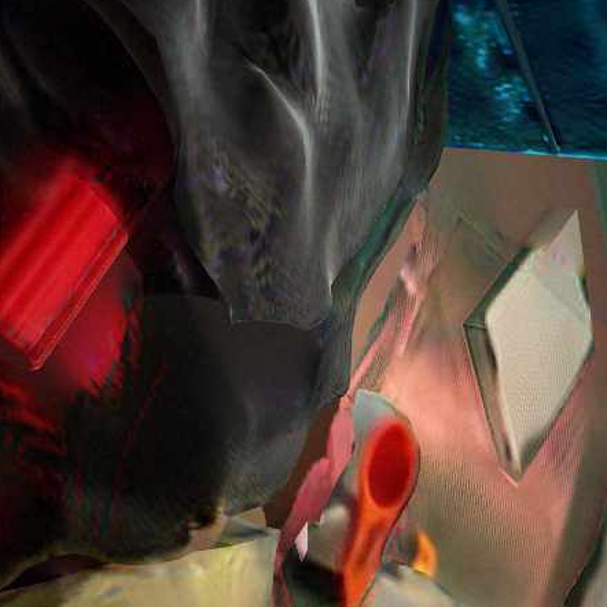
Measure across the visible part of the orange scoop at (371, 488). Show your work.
Physical span ≈ 15.4 cm
Opposite edges: (344, 584), (396, 405)
Span in pixels = √((396 - 344)² + (584 - 405)²) = 186 px
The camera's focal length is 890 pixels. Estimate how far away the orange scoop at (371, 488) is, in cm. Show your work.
Depth = focal length × physical span / span in pixels = 890 × 15.4 / 186 = 73.7 cm
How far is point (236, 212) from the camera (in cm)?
28.7
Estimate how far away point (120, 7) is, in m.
0.22
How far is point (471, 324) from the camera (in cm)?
96.3
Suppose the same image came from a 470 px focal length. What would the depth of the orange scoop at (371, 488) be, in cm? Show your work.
Depth = focal length × physical span / span in pixels = 470 × 15.4 / 186 = 38.9 cm
